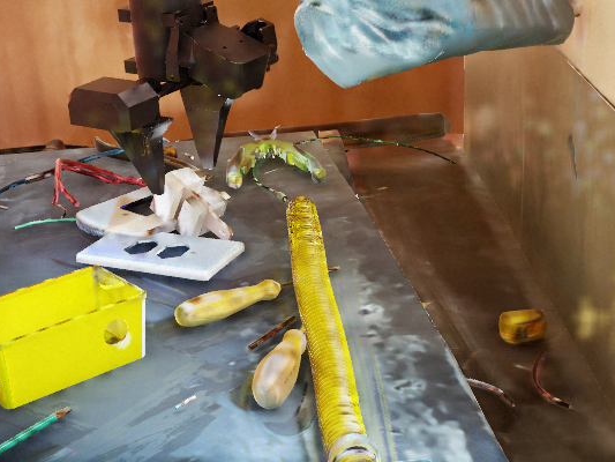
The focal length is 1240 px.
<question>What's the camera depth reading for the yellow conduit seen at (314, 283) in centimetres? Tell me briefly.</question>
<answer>Roughly 84.2 centimeters.</answer>
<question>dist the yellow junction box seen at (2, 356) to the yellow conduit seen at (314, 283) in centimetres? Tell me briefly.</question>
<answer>Estimated: 21.7 centimeters.</answer>
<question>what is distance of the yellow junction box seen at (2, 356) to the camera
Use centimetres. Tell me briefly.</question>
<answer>The camera is 74.2 centimeters from the yellow junction box seen at (2, 356).</answer>
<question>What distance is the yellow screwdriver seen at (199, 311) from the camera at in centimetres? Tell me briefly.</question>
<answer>Estimated at 84.3 centimeters.</answer>
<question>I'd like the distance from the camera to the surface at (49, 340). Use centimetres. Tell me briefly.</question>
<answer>Close to 76.0 centimeters.</answer>
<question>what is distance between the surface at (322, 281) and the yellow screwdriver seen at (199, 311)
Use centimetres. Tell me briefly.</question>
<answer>My estimate is 8.7 centimeters.</answer>
